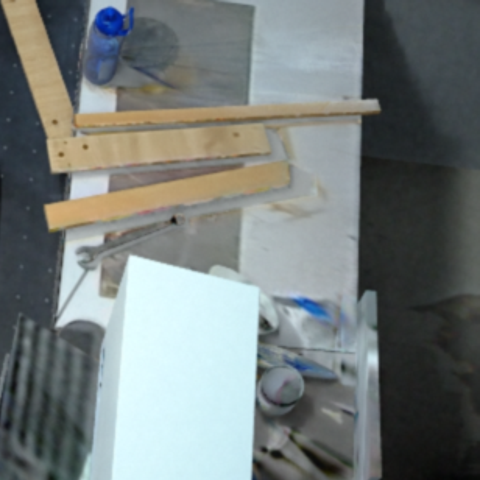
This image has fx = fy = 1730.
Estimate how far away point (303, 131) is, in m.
4.417
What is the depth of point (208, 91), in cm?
444.0
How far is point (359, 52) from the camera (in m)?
4.531
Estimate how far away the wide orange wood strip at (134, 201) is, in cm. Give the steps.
True span ~ 63.2 cm
Edge pixels: (45, 218), (289, 173)
Apparent span = sqrt((289 - 45)**2 + (218 - 173)**2) = 248 px
Distance from the camera = focal length * true span / apparent span = 1730 * 63.2 / 248 = 440.9 cm
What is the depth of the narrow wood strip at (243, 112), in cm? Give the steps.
True span ~ 79.5 cm
Edge pixels: (73, 121), (379, 106)
Apparent span = sqrt((379 - 73)**2 + (121 - 106)**2) = 306 px
Distance from the camera = focal length * true span / apparent span = 1730 * 79.5 / 306 = 449.5 cm
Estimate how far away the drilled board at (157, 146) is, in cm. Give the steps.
True span ~ 55.8 cm
Edge pixels: (48, 156), (266, 138)
Apparent span = sqrt((266 - 48)**2 + (156 - 138)**2) = 219 px
Distance from the camera = focal length * true span / apparent span = 1730 * 55.8 / 219 = 440.8 cm
